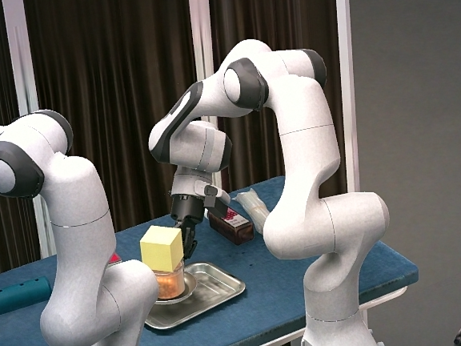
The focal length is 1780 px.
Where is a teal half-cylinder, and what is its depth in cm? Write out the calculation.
Position in the image: (15, 296)
Endpoints: (20, 282), (27, 306)
Size in the image = √((27 - 20)² + (306 - 282)²) = 25 px
Real size ≈ 5.6 cm
Depth = focal length × real size / size in the image = 1780 × 5.6 / 25 = 398.7 cm
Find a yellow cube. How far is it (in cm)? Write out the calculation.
Position in the image: (162, 243)
Endpoints: (159, 270), (164, 226)
Size in the image = √((164 - 159)² + (270 - 226)²) = 44 px
Real size ≈ 9.8 cm
Depth = focal length × real size / size in the image = 1780 × 9.8 / 44 = 396.5 cm
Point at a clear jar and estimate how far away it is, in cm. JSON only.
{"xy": [173, 289], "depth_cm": 389.8}
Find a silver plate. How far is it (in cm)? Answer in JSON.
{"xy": [191, 284], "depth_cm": 395.3}
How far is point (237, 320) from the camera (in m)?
3.899
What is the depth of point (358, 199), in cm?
354.0
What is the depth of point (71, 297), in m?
3.260
